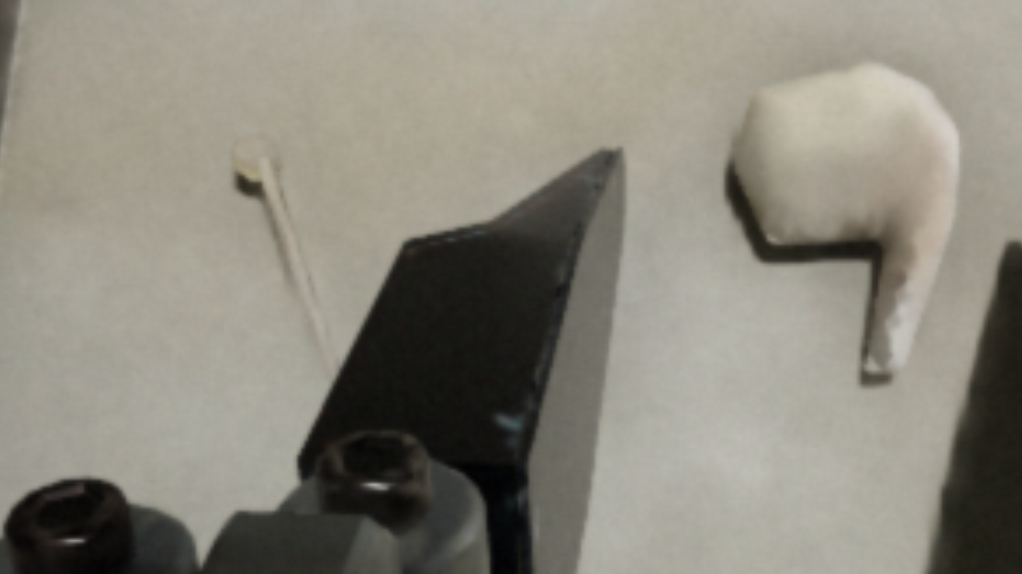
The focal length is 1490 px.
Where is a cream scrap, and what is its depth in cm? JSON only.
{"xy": [817, 166], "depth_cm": 13.8}
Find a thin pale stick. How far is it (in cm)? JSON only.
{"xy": [250, 155], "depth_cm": 14.4}
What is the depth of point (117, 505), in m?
0.07
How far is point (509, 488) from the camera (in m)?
0.08
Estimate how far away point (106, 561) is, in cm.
6.5
